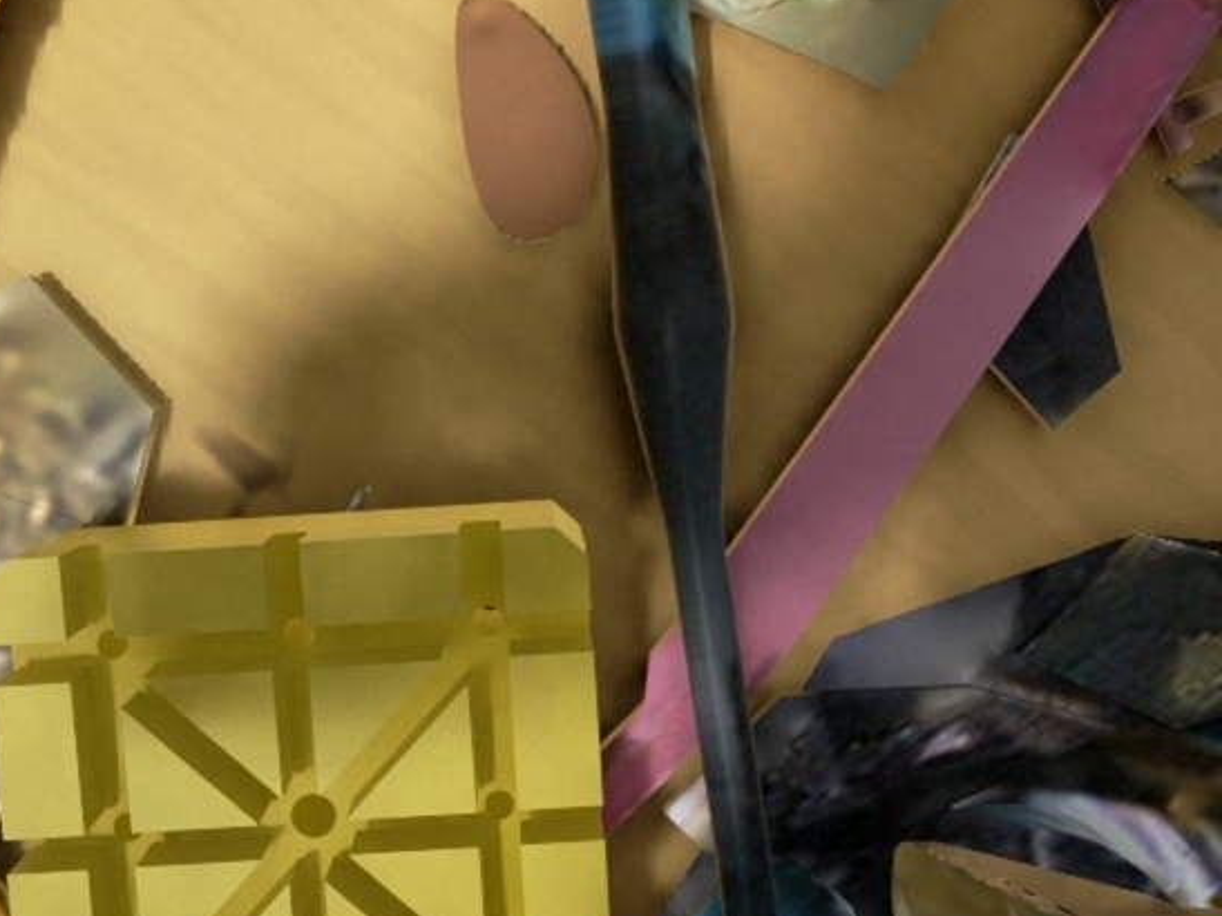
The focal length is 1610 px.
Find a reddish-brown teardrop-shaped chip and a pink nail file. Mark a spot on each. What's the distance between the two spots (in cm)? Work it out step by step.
Reddish-brown teardrop-shaped chip: at (532, 90), depth: about 17.3 cm
Pink nail file: at (1071, 141), depth: about 16.9 cm
Difference across the image: about 5.7 cm
Depth difference = 17.3 - 16.9 = 0.4 cm
Straight-line distance = sqrt(difference across the image^2 + depth difference^2) = sqrt(5.7^2 + 0.4^2) = 5.7 cm
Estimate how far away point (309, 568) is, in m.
0.15
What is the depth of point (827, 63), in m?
0.17
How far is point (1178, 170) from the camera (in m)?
0.18
